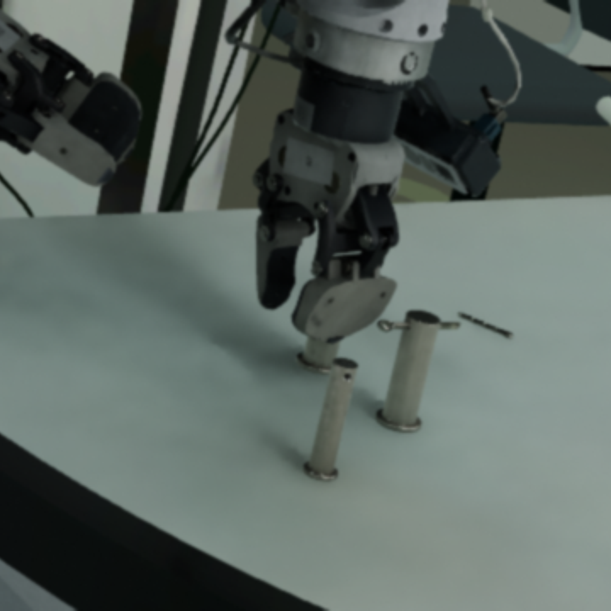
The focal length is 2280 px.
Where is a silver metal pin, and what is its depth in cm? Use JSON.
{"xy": [409, 391], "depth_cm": 125.7}
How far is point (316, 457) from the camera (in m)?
1.178
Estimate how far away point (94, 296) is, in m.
1.345
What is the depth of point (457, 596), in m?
1.094
